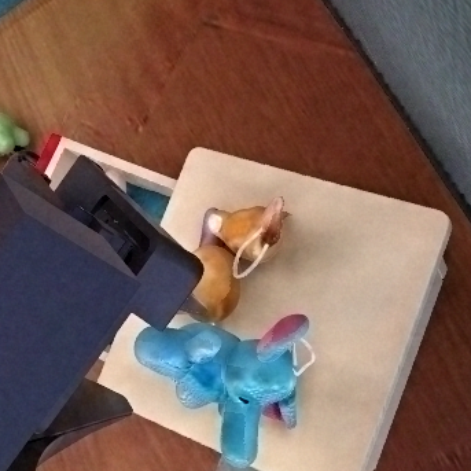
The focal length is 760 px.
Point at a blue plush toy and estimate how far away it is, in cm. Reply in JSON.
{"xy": [198, 364], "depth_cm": 34.1}
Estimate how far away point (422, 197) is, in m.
0.480
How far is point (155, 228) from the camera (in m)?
0.193
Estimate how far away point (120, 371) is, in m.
0.420
